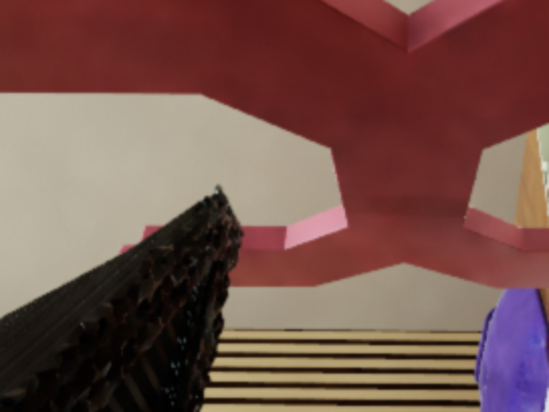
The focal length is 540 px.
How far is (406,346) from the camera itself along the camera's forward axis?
149.6cm

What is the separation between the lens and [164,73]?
95 millimetres

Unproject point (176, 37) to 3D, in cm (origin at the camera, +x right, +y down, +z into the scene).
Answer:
(-1.4, -2.6, 8.6)

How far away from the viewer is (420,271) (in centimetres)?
139.9

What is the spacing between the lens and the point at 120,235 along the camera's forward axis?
1.520 metres

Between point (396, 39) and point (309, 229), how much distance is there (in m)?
0.091

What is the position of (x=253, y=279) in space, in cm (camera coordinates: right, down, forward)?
(-0.5, 2.5, 20.3)

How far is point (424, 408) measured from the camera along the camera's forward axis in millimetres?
1340

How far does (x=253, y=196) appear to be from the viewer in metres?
1.362

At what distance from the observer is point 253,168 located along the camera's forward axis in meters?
1.311

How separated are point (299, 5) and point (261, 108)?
0.093ft

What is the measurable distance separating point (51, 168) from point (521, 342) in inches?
44.35

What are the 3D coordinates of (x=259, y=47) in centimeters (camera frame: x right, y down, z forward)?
(-0.2, -2.5, 8.5)

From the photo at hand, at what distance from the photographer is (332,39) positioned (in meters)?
0.080

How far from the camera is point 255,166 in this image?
1.307m
